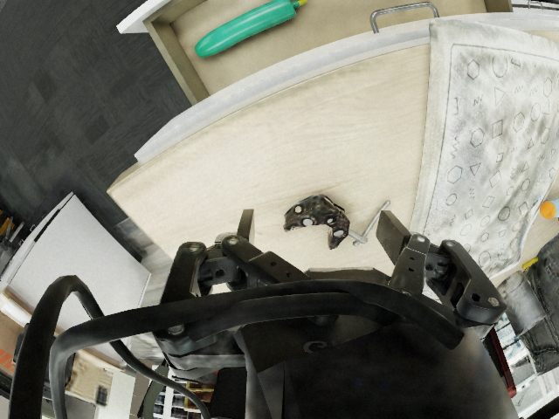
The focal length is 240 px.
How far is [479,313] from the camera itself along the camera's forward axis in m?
0.069

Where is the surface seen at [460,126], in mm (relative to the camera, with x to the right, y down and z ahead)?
(184, -85, 190)

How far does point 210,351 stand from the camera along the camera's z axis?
68 millimetres

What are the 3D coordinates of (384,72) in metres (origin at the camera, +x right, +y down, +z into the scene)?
(0.088, -0.114, 0.168)

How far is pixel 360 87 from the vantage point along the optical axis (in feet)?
0.584

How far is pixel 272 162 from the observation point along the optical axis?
0.222 m

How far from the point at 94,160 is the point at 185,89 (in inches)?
45.21

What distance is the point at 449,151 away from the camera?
0.684 ft

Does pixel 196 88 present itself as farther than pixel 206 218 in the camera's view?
Yes

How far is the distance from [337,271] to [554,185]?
1.669 feet

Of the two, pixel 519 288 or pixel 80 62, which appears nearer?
pixel 519 288

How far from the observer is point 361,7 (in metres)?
0.331

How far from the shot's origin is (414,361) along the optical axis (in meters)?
0.034

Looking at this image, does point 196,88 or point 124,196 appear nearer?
point 124,196

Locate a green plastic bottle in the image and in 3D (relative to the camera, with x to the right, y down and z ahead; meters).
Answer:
(262,17), at (-0.029, -0.329, 0.327)

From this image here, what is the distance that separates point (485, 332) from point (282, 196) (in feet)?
0.683

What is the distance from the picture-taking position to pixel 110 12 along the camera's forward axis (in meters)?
0.631

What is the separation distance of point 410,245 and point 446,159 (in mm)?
169
